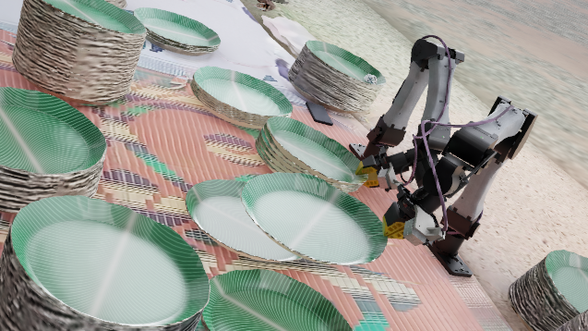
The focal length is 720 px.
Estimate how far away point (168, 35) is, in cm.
252.8
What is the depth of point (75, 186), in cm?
142.1
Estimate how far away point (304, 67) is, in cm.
251.4
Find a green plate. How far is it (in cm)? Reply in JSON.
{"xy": [303, 205], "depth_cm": 156.7}
